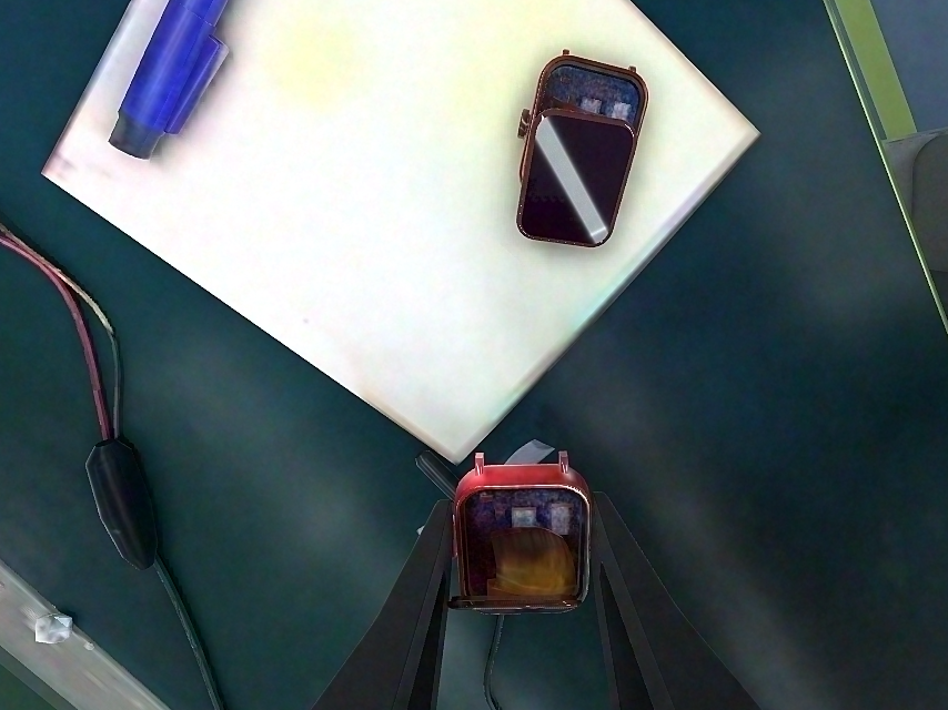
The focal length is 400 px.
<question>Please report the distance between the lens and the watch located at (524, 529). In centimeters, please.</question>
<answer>It's roughly 10.4 centimeters from the lens.</answer>
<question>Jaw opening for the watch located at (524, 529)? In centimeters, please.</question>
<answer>Probably around 3.6 centimeters.</answer>
